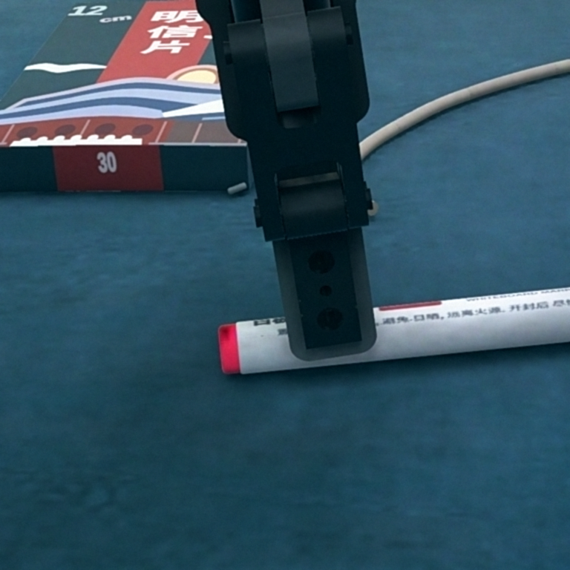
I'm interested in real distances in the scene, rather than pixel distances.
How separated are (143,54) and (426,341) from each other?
0.754 ft

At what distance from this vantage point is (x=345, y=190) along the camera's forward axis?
0.404 meters

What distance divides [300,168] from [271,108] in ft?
0.320

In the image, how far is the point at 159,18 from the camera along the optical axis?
702mm

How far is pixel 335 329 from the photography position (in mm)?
445

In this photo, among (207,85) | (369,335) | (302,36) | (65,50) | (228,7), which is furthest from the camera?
(65,50)

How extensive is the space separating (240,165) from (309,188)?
0.178 meters

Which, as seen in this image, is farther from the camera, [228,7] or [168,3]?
[168,3]

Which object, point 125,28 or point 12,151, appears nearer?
point 12,151

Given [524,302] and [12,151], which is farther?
[12,151]

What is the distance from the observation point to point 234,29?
0.378 m

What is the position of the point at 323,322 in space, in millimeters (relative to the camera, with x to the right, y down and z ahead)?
(10, 9, 446)

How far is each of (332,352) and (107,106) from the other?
199mm

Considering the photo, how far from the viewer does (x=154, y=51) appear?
26.34 inches

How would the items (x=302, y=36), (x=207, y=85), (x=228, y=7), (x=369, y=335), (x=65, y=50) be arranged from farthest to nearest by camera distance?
1. (x=65, y=50)
2. (x=207, y=85)
3. (x=369, y=335)
4. (x=228, y=7)
5. (x=302, y=36)

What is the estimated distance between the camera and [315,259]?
0.439 meters

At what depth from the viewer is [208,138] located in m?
0.592

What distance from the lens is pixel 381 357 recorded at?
0.483 meters

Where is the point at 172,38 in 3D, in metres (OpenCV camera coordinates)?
(-0.042, -0.093, 0.680)

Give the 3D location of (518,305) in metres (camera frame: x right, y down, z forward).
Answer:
(0.062, 0.005, 0.481)

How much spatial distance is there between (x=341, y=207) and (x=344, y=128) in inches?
0.96

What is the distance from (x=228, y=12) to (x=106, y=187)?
7.43 inches

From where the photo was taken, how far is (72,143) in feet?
1.956
